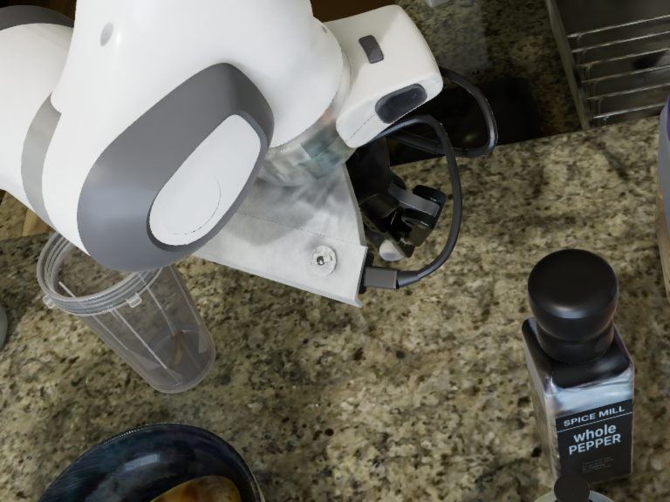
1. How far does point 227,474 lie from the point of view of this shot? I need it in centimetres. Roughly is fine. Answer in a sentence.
That's 59 centimetres.
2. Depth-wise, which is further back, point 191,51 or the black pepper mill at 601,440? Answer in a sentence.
The black pepper mill at 601,440 is the farther one.
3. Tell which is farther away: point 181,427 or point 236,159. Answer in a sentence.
Point 181,427, it's more distant.
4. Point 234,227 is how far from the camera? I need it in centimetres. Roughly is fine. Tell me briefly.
Looks like 49 centimetres.
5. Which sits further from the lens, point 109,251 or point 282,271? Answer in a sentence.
The farther one is point 282,271.
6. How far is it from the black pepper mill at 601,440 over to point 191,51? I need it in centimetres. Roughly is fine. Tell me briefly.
Best guess: 34 centimetres.
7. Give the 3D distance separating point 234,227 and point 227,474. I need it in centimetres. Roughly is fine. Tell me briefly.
Estimated: 21 centimetres.
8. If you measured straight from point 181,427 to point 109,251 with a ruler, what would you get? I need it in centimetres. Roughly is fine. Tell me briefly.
roughly 25 centimetres
